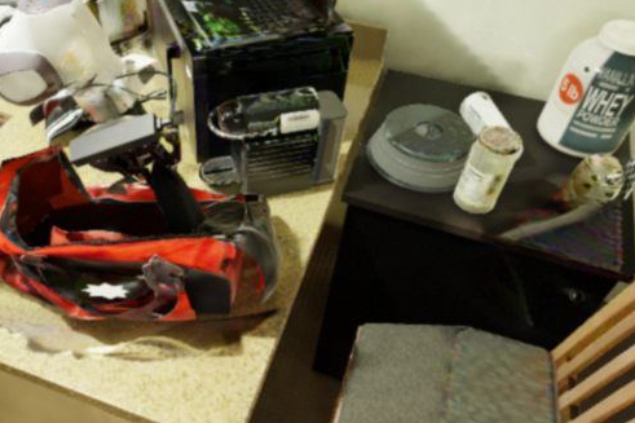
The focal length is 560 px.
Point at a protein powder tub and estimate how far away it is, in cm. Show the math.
Pixel: (596, 92)
Endpoints: (571, 155), (622, 53)
Apparent size = sqrt((622 - 571)^2 + (155 - 53)^2) = 114 px
Physical size: about 25.8 cm
Distance = focal length * physical size / apparent size = 560 * 25.8 / 114 = 126.7 cm
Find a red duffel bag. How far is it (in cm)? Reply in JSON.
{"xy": [149, 281], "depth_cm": 86.6}
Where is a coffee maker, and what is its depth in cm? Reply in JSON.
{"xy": [268, 162], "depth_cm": 117.4}
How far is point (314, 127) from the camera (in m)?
1.158
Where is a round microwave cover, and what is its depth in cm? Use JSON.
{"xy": [398, 167], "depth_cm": 131.1}
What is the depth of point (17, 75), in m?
0.742
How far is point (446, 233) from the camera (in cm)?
128.3
